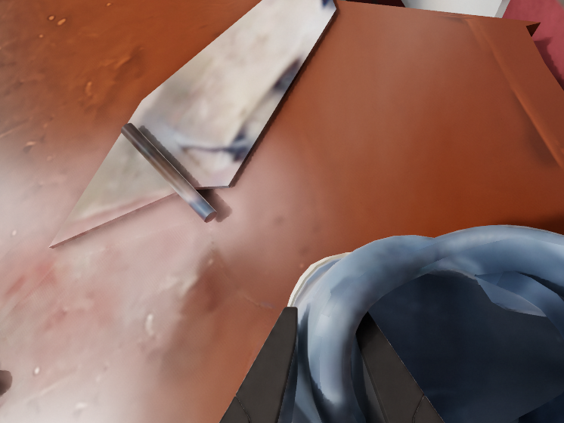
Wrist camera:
Prompt: I want to know how far the point at (191, 117) is from the camera. Answer in cm. Reply in plain English.
Response: Roughly 28.3 cm.

Prompt: I want to know how far the point at (235, 159) is from the camera. Answer in cm. Reply in plain English.
Response: Roughly 26.9 cm.

Prompt: I want to know how far the point at (421, 288) is from the camera. Answer in cm. Reply in plain English.
Response: Roughly 17.7 cm.

